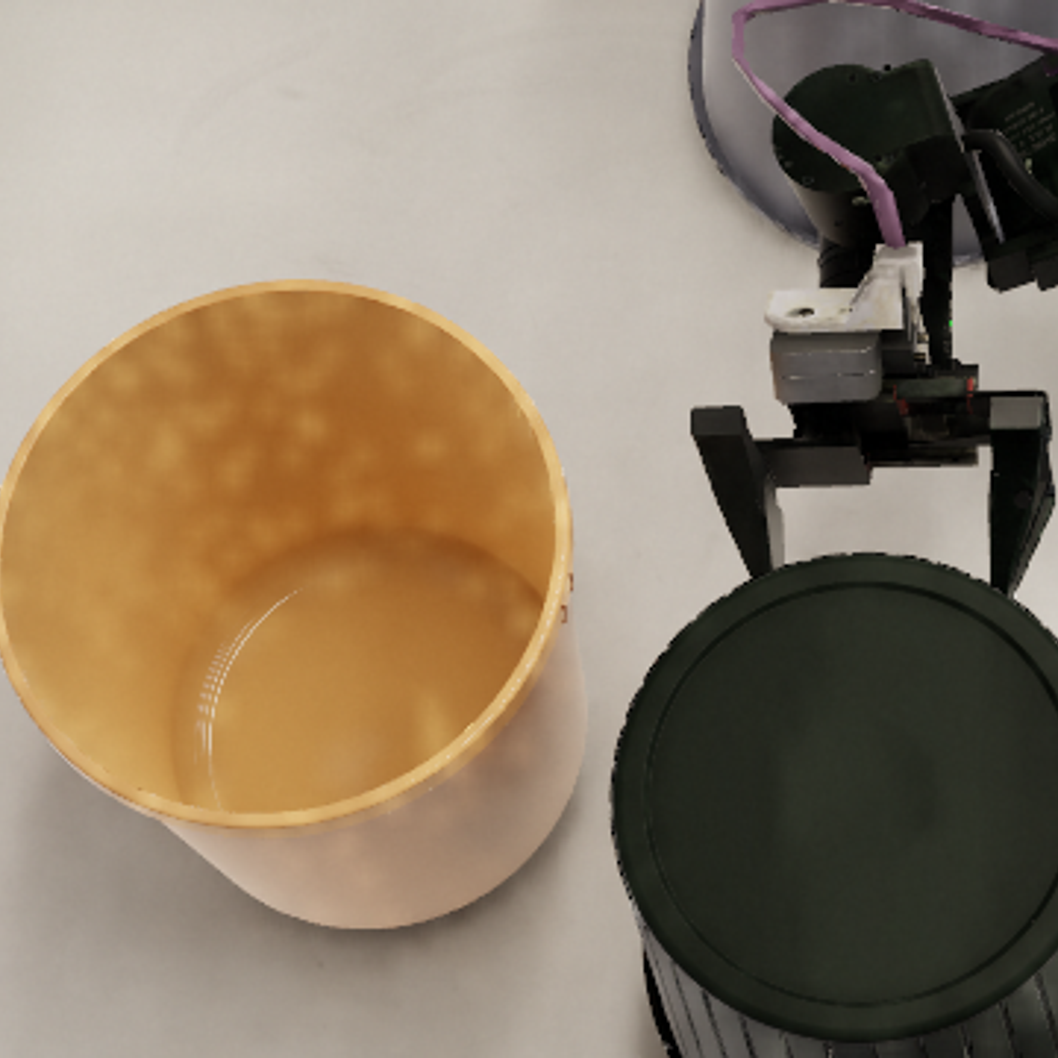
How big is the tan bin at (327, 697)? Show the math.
Real span ≈ 29.8 cm
Opposite edges: (51, 397), (578, 767)
Apparent span = √((578 − 51)² + (767 − 397)²) = 644 px
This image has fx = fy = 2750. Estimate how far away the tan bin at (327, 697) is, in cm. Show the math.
Depth = focal length × real span ÷ apparent span = 2750 × 29.8 ÷ 644 = 127.3 cm
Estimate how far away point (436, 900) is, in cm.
129.6
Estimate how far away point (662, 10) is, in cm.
152.8
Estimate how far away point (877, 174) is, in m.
1.041
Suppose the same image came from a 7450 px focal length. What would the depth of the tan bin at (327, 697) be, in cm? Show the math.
Depth = focal length × real span ÷ apparent span = 7450 × 29.8 ÷ 644 = 344.7 cm
